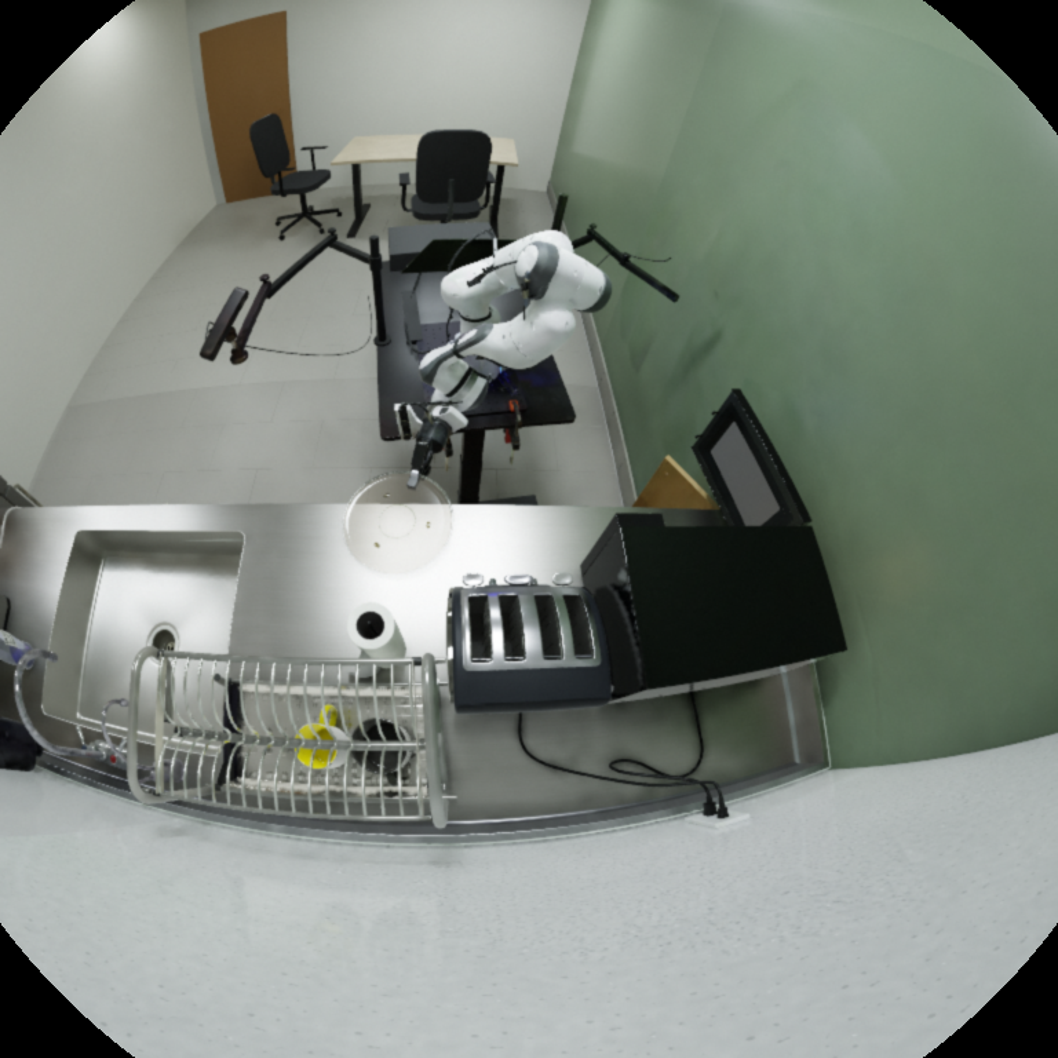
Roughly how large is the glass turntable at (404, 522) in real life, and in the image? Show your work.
True span ≈ 26.4 cm
Edges: (341, 522), (453, 522)
Span in the image = 453 - 341 = 112 px
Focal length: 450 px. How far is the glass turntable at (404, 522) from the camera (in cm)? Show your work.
Depth = focal length * true span / span in the image = 450 * 26.4 / 112 = 106.1 cm
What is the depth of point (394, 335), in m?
1.441
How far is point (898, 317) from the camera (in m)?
0.633
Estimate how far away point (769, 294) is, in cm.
104.0
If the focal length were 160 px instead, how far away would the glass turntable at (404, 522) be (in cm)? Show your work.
Depth = focal length * true span / span in the image = 160 * 26.4 / 112 = 37.7 cm
